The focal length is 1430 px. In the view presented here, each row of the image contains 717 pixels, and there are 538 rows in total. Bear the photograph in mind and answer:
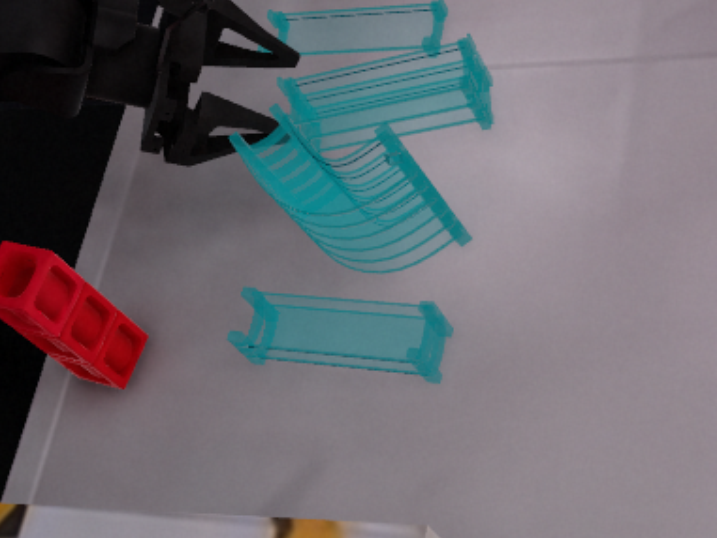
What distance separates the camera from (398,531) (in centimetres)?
74.3

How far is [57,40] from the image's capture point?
94.3 cm

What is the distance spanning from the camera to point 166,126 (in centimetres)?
99.7

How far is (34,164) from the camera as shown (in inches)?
70.24

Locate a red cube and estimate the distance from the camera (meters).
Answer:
(47, 283), 0.936 meters

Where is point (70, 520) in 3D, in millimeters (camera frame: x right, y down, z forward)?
(-165, 143, 821)

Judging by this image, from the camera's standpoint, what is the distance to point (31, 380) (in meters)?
1.624

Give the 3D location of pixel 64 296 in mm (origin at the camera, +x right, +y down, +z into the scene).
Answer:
(-196, 18, 953)

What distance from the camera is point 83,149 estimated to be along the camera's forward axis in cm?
176.5

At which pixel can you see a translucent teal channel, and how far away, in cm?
(360, 79), 102.4 cm

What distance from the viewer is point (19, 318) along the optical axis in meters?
0.961

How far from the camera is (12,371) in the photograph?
1.641 metres
